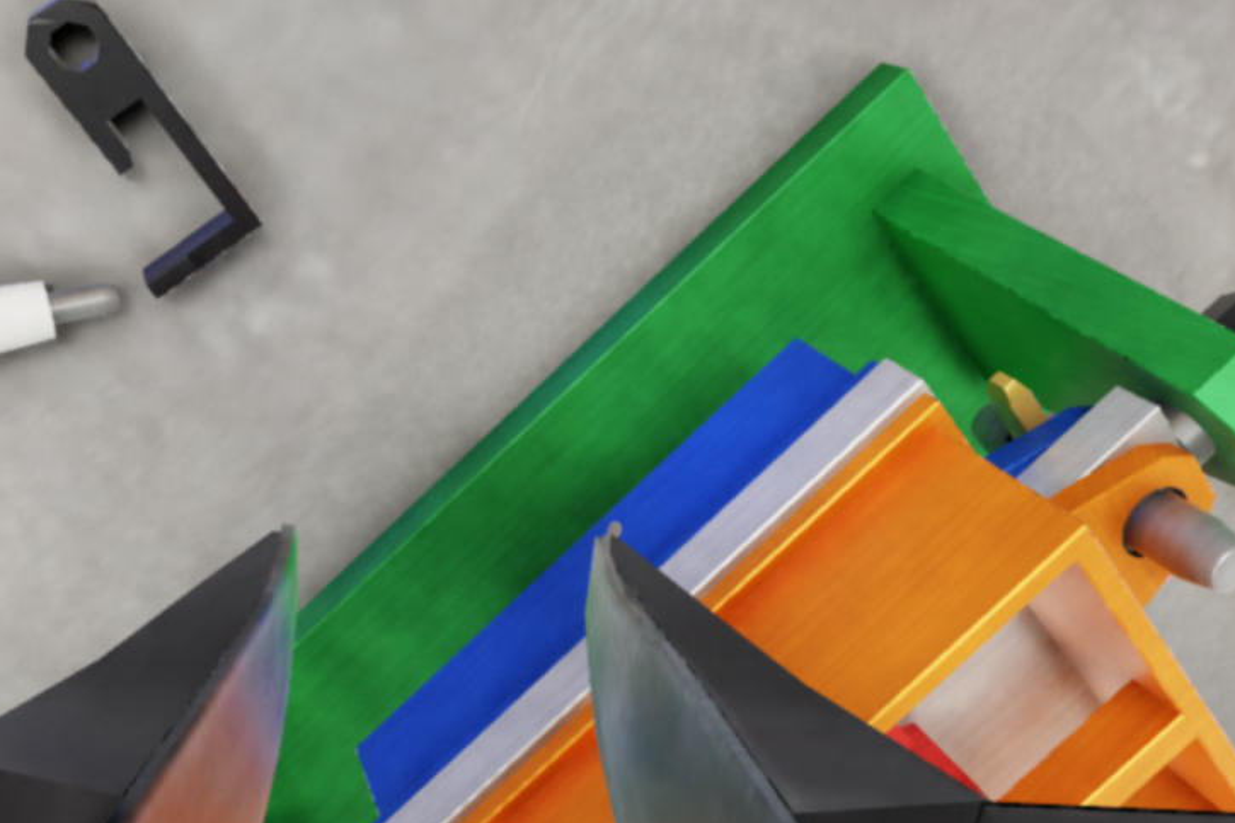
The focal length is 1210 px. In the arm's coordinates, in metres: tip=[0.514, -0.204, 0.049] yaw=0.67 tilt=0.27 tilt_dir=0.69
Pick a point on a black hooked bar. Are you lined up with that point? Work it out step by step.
Black hooked bar: pixel (120, 86)
Where the gripper would land: (270, 258)
Offset right in the image ≈ -0.028 m
Offset up in the image ≈ 0.035 m
Image right, in the arm's axes = (cos(yaw), sin(yaw)) = (cos(0.67), sin(0.67)) = (0.784, 0.621)
Image up, in the arm's axes = (-sin(yaw), cos(yaw)) = (-0.621, 0.784)
Move = offset right × image right + offset up × image up = -0.028 × (0.784, 0.621) + 0.035 × (-0.621, 0.784) = (-0.044, 0.010) m
Goal = tip + move = (0.514, -0.204) + (-0.044, 0.010) = (0.470, -0.194) m
Distance to move = √((-0.044)² + 0.010²) = 0.045 m
Lined up (within 0.02 m)? 0.045 ≥ 0.02, so no
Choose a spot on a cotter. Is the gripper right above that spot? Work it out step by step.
Cotter: pixel (1005, 394)
Where the gripper would land: (270, 258)
Offset right in the image ≈ 0.124 m
Offset up in the image ≈ -0.008 m
Image right, in the arm's axes = (cos(yaw), sin(yaw)) = (cos(0.67), sin(0.67)) = (0.784, 0.621)
Image up, in the arm's axes = (-sin(yaw), cos(yaw)) = (-0.621, 0.784)
Move = offset right × image right + offset up × image up = 0.124 × (0.784, 0.621) + (-0.008) × (-0.621, 0.784) = (0.102, 0.071) m
Goal = tip + move = (0.514, -0.204) + (0.102, 0.071) = (0.616, -0.133) m
Distance to move = √(0.102² + 0.071²) = 0.124 m
Lined up (within 0.02 m)? 0.124 ≥ 0.02, so no
